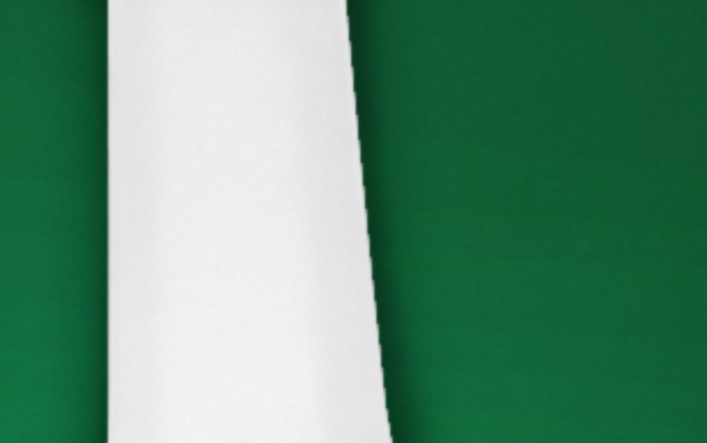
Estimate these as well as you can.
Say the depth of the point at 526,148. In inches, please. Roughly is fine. 6 in.
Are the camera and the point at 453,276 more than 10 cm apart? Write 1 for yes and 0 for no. 1
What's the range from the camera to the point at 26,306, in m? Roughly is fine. 0.13 m.
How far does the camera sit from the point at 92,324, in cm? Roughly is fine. 13 cm.
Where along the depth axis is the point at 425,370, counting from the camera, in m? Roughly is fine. 0.13 m.
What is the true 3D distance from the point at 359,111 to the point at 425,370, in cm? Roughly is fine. 2 cm.
